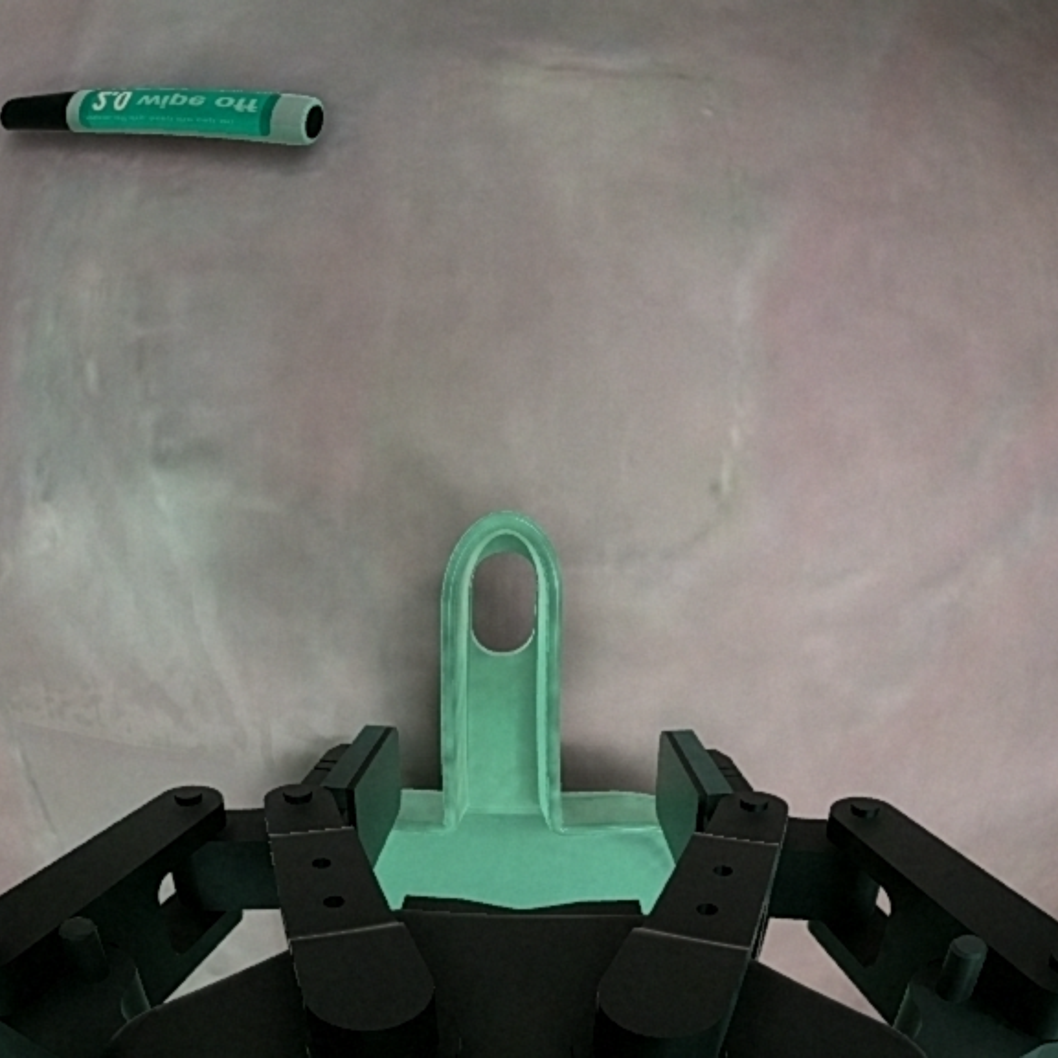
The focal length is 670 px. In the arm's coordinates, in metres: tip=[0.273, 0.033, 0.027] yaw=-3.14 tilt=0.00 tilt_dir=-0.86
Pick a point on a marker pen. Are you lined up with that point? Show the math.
Marker pen: pixel (300, 125)
Spot straight below the gripper: (529, 740)
Offset right in the image ~ -0.071 m
Offset up in the image ~ 0.173 m
Image right, in the arm's axes = (cos(yaw), sin(yaw)) = (cos(-3.14), sin(-3.14)) = (-1.000, -0.002)
Image up, in the arm's axes = (-sin(yaw), cos(yaw)) = (0.002, -1.000)
Move = offset right * image right + offset up * image up = -0.071 * (-1.000, -0.002) + 0.173 * (0.002, -1.000) = (0.071, -0.173) m
New position = tip + move = (0.273, 0.033) + (0.071, -0.173) = (0.344, -0.140) m
Length of the move = sqrt(0.071**2 + (-0.173)**2) = 0.187 m
Lined up (within 0.02 m)? 0.187 >= 0.02, so no
